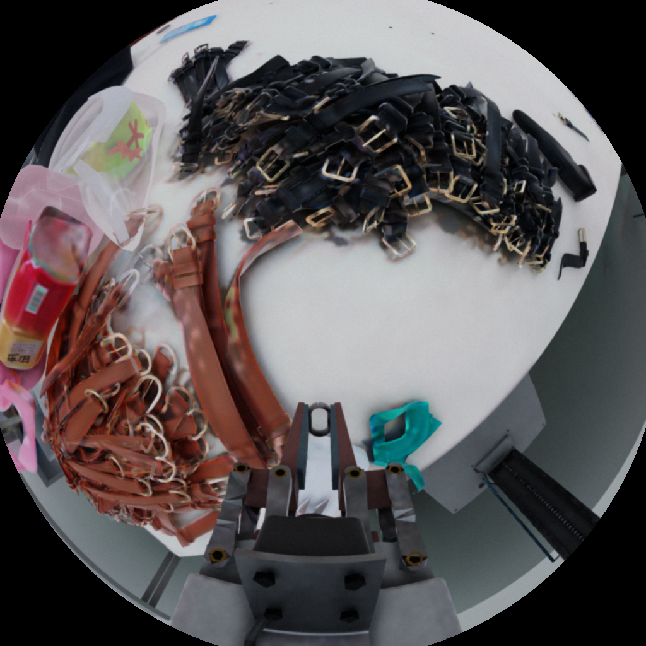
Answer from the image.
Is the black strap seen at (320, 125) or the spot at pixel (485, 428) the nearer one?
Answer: The black strap seen at (320, 125) is nearer.
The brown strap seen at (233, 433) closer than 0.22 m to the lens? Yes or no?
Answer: Yes.
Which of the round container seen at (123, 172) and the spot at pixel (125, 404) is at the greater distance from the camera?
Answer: My answer is the spot at pixel (125, 404).
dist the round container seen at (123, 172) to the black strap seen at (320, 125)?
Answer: They're about 17.3 cm apart.
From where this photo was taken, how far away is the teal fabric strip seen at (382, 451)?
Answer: About 19.7 cm from the camera.
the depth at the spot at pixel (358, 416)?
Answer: I'd say 21.1 cm.
